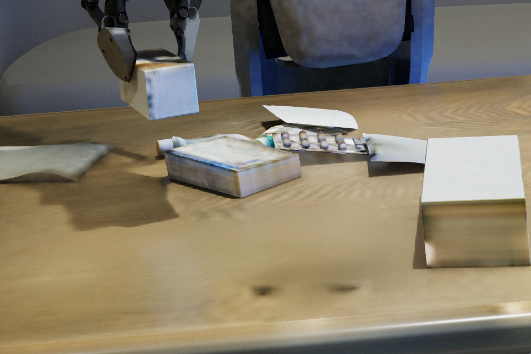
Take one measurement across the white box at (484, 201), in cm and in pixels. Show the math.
True span ≈ 7.5 cm
Opposite edges: (420, 204), (525, 200)
Apparent span = √((525 − 420)² + (204 − 200)²) = 105 px
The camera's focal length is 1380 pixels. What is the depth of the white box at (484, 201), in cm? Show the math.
Depth = focal length × true span / apparent span = 1380 × 7.5 / 105 = 98.6 cm
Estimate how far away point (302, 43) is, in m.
1.577
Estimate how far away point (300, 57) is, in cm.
159.0
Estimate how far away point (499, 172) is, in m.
1.056
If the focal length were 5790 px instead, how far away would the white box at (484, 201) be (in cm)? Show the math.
Depth = focal length × true span / apparent span = 5790 × 7.5 / 105 = 413.6 cm
